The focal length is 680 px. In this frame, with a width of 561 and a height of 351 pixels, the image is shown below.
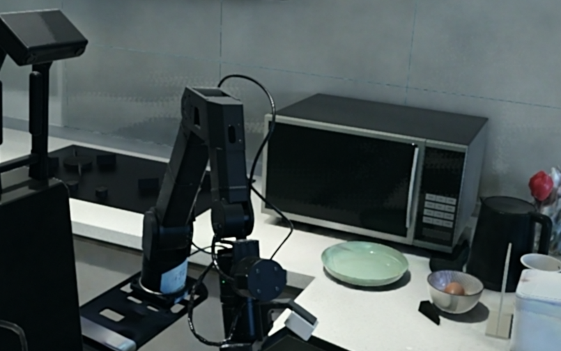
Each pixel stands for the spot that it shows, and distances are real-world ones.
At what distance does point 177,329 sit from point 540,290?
933 mm

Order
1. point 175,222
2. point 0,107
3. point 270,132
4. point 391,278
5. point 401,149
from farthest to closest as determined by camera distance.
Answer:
point 401,149
point 391,278
point 175,222
point 270,132
point 0,107

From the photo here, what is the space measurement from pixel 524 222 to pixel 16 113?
6.176ft

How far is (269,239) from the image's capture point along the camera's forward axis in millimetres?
1709

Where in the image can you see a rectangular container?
[544, 344]

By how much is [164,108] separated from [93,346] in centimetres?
124.5

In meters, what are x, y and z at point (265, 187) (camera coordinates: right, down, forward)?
(-0.038, 0.032, 1.765)

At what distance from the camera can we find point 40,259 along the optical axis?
0.95 meters

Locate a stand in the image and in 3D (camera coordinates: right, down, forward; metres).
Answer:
[495, 322], at (0.433, 0.296, 1.342)

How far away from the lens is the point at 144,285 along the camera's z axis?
4.228 feet

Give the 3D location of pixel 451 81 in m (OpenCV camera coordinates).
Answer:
(0.473, -0.260, 1.866)

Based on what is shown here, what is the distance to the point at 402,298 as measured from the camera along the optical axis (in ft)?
4.71

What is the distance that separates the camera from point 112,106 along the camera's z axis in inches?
93.24

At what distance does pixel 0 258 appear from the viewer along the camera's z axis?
0.89 metres

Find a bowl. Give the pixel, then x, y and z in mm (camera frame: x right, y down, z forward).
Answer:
(442, 279), at (346, 223, 1434)

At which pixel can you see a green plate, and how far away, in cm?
[345, 267], 156.2 cm

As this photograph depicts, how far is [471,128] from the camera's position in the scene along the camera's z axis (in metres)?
1.70

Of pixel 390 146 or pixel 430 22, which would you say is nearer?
pixel 390 146

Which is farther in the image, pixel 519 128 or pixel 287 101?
pixel 287 101

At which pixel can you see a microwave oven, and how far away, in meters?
[429,195], 1.585 meters

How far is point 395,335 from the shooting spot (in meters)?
1.29

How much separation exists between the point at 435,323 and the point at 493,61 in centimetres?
80.5
